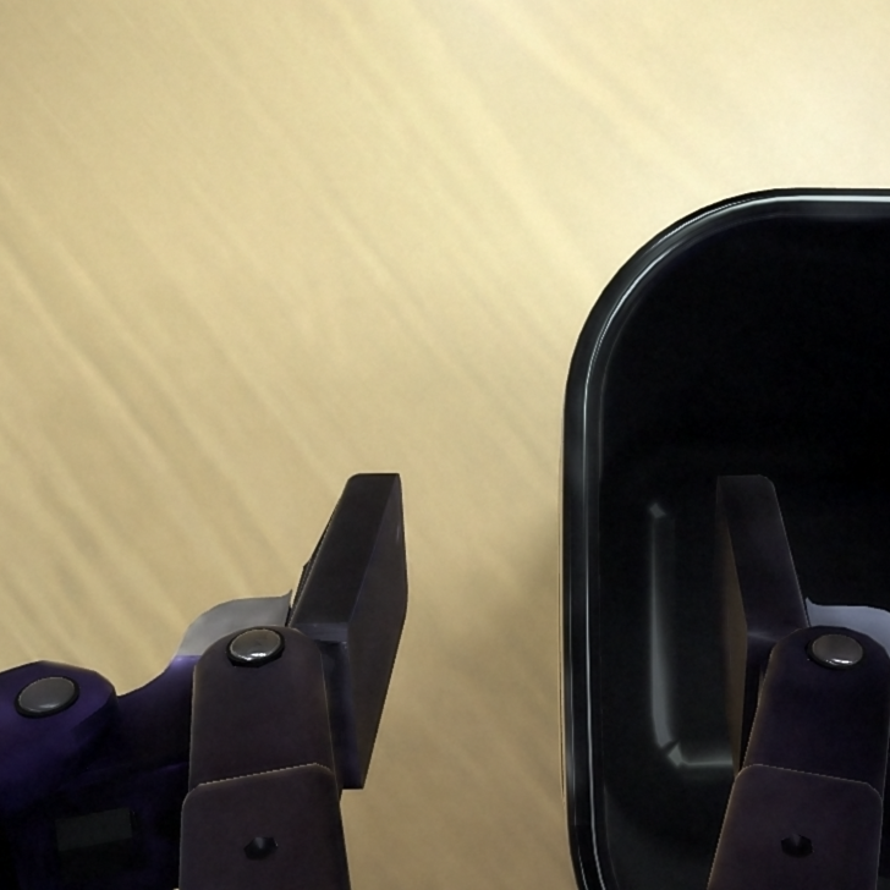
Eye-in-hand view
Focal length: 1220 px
- distance left right from fingers to pixel (697, 452) in cm?
- 3.2 cm to the right
- How much further along its pointing direction must the tool tip go to reach the level of pixel (697, 452) in cm?
- 15.4 cm
- What is the depth gap between the gripper fingertips and pixel (682, 445), along the approach direction only in cm?
- 15.3 cm
- sideways offset pixel (682, 445) vs gripper
I need it in cm.
- 2.8 cm to the right
